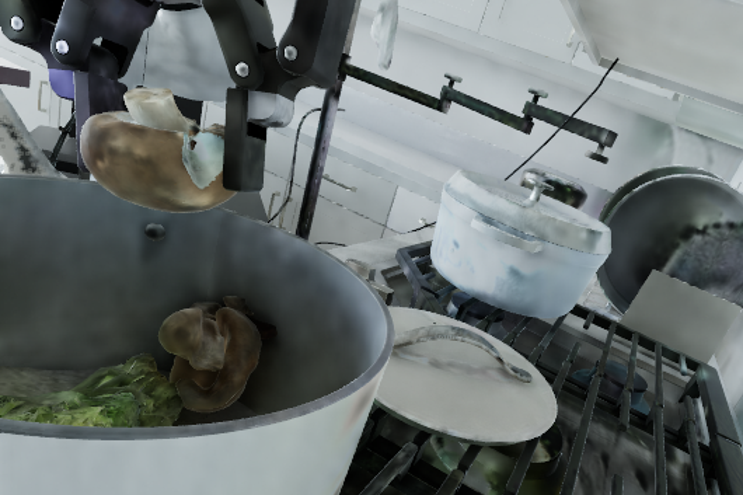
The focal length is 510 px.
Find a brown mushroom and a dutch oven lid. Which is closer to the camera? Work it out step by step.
Brown mushroom: pixel (119, 145), depth ≈ 17.7 cm
Dutch oven lid: pixel (475, 190), depth ≈ 61.7 cm
Comparison: 17.7 < 61.7
Closer: brown mushroom
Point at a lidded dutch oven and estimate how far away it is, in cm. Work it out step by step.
Position in the image: (548, 269)
Endpoints: (434, 233), (582, 293)
Span in pixels = sqrt((582 - 434)^2 + (293 - 233)^2) = 160 px
Actual span ≈ 20.8 cm
Depth = focal length * actual span / span in pixels = 510 * 20.8 / 160 = 66.3 cm
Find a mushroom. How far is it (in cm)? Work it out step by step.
Position in the image: (208, 375)
Endpoints: (197, 303), (242, 393)
Span in pixels = sqrt((242 - 197)^2 + (393 - 303)^2) = 101 px
Actual span ≈ 5.8 cm
Depth = focal length * actual span / span in pixels = 510 * 5.8 / 101 = 29.3 cm
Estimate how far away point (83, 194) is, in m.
0.256
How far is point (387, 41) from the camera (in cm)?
111.6
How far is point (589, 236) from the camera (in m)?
0.614
